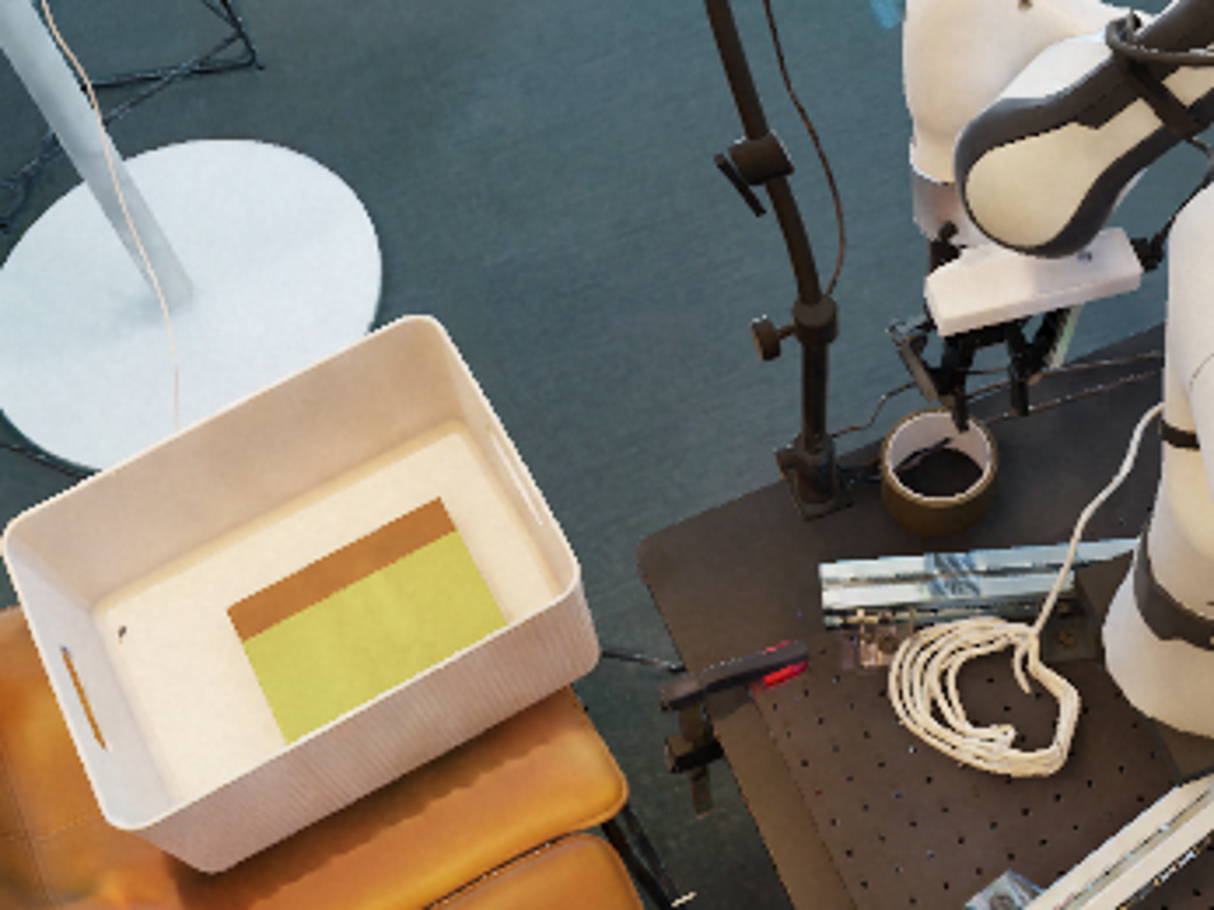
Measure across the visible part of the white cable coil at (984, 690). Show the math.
Actual size ≈ 11.0 cm
Edges: (966, 762), (1002, 620)
Size in the image = √((1002 - 966)² + (762 - 620)²) = 146 px
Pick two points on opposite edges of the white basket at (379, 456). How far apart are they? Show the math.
Actual size ≈ 39.8 cm
Edges: (67, 721), (530, 476)
Size in the image = √((530 - 67)² + (721 - 476)²) = 524 px
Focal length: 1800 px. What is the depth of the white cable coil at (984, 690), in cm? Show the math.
Depth = focal length · actual size / size in the image = 1800 · 11.0 / 146 = 135.6 cm
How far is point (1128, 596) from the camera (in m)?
1.23
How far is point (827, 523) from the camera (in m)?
1.43
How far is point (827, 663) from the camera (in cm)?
135.9
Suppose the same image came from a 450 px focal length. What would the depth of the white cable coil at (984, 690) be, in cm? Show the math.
Depth = focal length · actual size / size in the image = 450 · 11.0 / 146 = 33.9 cm
